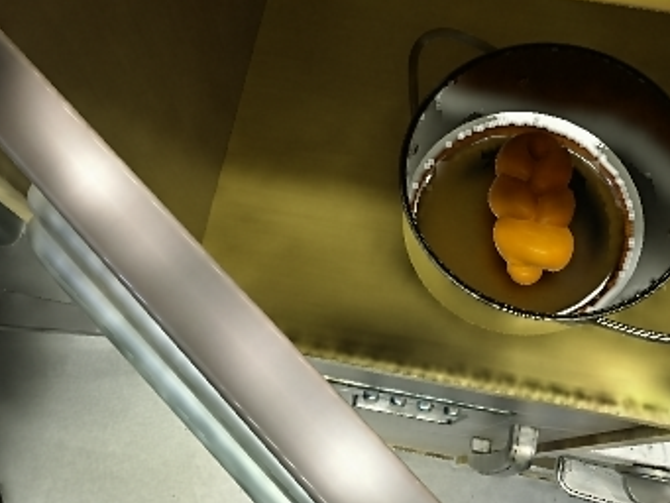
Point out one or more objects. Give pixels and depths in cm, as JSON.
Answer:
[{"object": "orange toy", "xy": [547, 240], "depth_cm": 29.5}, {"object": "oven knob", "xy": [659, 488], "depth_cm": 48.9}, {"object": "silver pot", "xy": [572, 103], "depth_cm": 31.7}]

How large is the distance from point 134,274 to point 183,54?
22.3 centimetres

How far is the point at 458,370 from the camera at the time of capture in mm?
300

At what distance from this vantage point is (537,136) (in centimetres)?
31.7

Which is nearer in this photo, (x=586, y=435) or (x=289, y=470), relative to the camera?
(x=289, y=470)

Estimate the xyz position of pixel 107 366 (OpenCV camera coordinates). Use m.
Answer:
(-0.400, 0.205, 1.059)

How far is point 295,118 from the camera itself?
13.87 inches

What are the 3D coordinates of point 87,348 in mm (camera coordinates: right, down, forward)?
(-437, 175, 1071)

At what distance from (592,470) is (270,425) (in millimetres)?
608

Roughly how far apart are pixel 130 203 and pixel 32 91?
18 millimetres

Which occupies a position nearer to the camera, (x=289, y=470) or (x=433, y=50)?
(x=289, y=470)

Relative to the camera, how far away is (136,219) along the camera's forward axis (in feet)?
0.219

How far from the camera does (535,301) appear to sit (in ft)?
1.019

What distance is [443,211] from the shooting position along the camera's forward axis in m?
0.329

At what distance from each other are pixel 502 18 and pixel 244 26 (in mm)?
146

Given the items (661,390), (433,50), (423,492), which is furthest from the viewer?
(433,50)

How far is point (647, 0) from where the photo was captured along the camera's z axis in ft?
0.228

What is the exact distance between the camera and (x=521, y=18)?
1.219 feet
